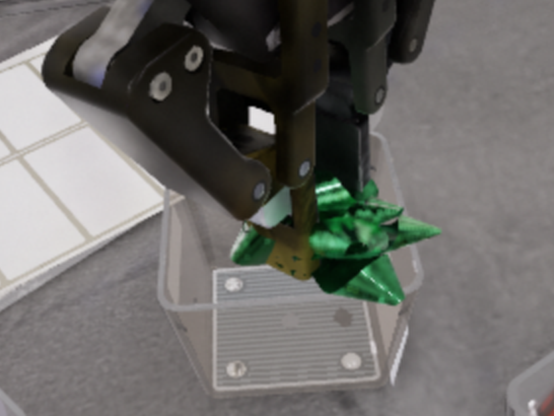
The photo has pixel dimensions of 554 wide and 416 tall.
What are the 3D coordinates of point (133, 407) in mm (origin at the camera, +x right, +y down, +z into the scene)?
(-64, 89, 346)

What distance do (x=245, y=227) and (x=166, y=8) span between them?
9.8 cm

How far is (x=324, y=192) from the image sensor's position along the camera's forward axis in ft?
0.717

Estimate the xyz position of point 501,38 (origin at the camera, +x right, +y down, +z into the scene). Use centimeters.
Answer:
(15.5, -11.7, 55.4)

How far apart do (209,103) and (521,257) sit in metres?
0.250

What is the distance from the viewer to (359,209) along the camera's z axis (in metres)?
0.219

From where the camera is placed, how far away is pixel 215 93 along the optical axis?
19.7 centimetres

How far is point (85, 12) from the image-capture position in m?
0.628

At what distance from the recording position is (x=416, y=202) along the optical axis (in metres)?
0.436

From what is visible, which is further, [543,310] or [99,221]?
[99,221]

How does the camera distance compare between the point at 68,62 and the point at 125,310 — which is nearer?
the point at 68,62

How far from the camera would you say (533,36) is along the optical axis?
0.553 metres

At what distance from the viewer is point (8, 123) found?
511mm

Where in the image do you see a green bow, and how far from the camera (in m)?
(351, 261), 0.233 m

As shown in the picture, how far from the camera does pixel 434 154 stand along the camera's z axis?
0.465 meters

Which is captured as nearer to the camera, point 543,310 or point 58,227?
point 543,310

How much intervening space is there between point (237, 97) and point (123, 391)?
195 mm

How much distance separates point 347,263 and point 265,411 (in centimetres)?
13.3
